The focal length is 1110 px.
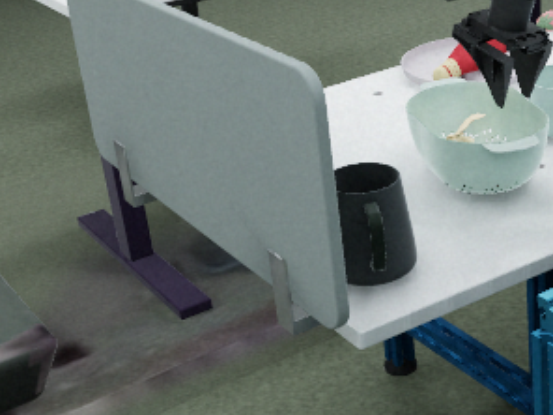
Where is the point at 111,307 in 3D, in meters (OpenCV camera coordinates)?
(-0.377, 0.229, 2.614)

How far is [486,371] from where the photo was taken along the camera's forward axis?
1.91 metres

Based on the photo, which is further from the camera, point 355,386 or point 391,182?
point 355,386

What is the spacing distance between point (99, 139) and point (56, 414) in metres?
0.67

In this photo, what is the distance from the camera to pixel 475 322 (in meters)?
2.35

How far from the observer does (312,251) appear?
1.26 m

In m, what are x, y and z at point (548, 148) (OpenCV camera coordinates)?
(0.418, -0.090, 1.687)

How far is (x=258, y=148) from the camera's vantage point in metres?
1.31

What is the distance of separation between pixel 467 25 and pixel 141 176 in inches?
21.87

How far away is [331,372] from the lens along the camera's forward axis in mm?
2252

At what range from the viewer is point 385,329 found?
1.30 m

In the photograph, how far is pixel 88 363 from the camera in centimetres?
240.8

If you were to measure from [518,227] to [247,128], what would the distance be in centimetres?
40.4

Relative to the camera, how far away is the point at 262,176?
1324mm

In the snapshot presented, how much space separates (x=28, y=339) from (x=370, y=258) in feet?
3.48

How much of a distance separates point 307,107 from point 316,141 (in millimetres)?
37

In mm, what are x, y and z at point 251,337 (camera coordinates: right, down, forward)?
(-53, 278, 2414)

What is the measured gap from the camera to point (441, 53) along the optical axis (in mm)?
2153

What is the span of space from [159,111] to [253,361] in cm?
89.6
